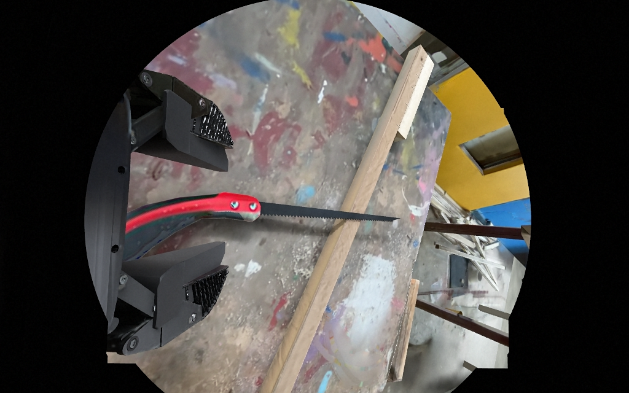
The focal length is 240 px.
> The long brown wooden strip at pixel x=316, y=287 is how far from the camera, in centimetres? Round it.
31 cm
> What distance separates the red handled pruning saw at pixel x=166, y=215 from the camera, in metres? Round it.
0.22 m
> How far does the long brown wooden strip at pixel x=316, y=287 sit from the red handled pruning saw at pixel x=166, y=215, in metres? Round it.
0.19 m
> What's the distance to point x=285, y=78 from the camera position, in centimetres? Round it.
31 cm
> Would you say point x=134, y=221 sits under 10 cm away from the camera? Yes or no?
no
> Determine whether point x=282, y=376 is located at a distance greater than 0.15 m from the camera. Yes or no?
yes
